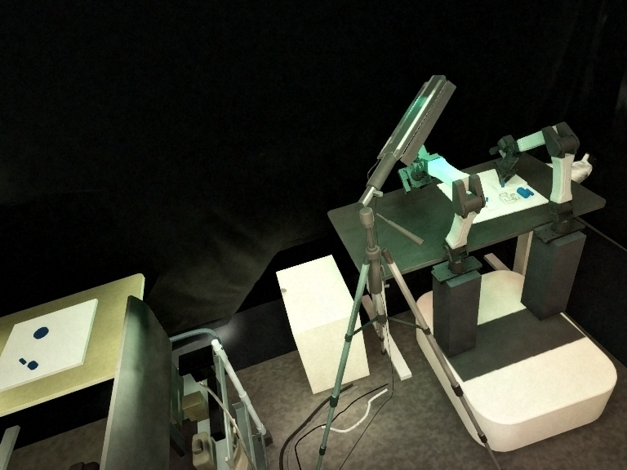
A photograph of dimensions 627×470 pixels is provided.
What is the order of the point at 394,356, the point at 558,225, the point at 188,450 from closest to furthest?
the point at 188,450 → the point at 558,225 → the point at 394,356

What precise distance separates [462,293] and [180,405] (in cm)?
116.8

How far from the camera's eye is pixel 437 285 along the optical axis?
5.671 ft

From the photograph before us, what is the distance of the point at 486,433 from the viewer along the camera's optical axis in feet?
5.634

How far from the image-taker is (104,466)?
85.3 cm

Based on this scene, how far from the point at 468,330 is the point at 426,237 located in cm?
45.7

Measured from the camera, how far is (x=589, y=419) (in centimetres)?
176.5

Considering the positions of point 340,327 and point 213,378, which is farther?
point 340,327

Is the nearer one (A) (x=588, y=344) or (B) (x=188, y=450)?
(B) (x=188, y=450)

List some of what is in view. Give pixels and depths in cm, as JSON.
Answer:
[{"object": "small brown box", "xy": [191, 405], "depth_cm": 134.9}, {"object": "studio light", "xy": [399, 141], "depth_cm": 128.5}, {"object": "cart", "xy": [256, 441], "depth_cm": 195.9}]

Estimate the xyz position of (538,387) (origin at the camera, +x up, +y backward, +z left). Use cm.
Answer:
(-65.0, -170.2, -95.5)

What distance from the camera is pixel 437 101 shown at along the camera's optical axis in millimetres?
1359

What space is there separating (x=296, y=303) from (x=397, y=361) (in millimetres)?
689

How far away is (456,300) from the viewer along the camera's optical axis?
1660 millimetres

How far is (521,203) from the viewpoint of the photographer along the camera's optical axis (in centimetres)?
191.9

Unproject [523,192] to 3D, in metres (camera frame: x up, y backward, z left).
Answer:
(0.203, -1.934, -1.014)

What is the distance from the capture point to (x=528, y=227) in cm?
179.0

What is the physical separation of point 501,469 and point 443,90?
1571mm
